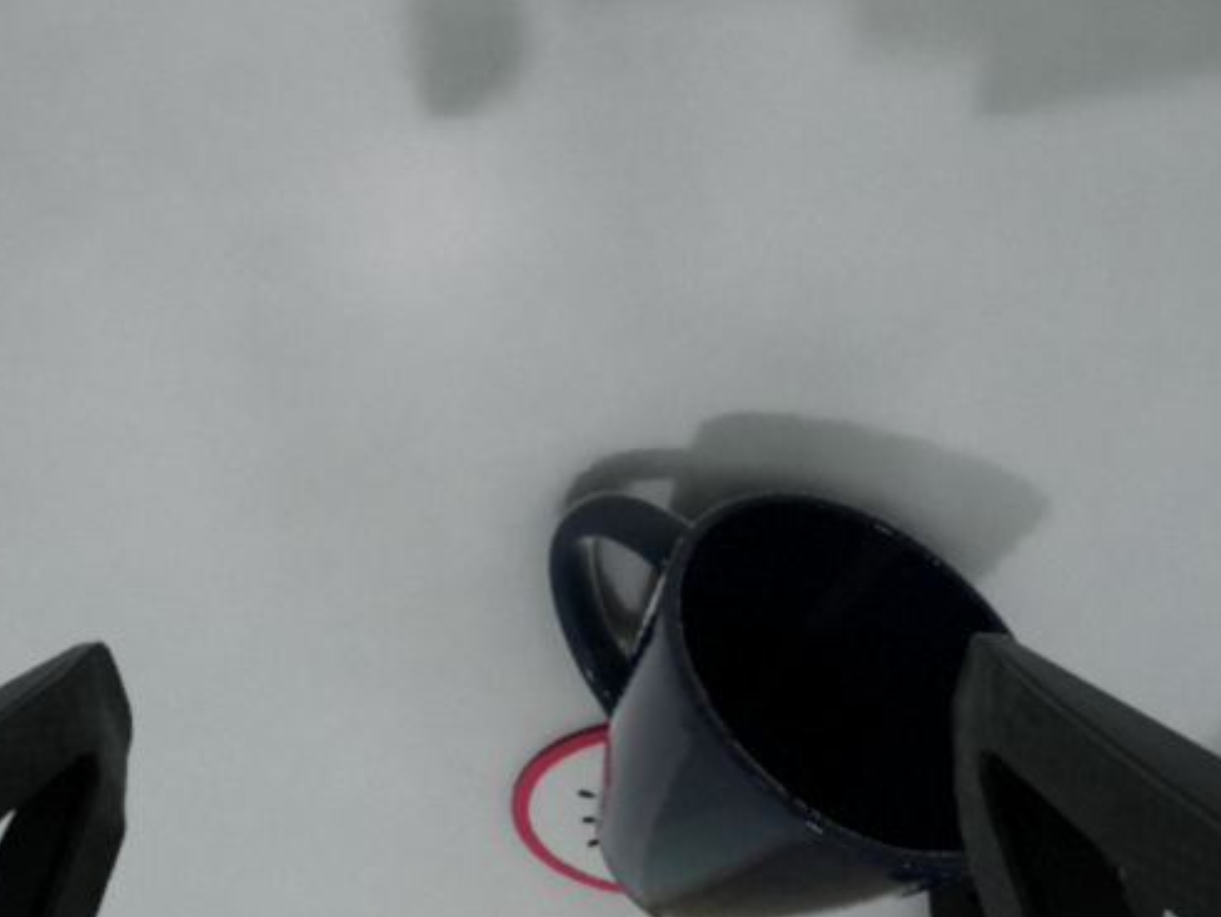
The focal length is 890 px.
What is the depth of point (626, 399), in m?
0.209
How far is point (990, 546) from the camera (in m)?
0.226
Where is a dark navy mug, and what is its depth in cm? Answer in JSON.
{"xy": [721, 788], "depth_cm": 16.8}
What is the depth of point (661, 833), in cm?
19.5
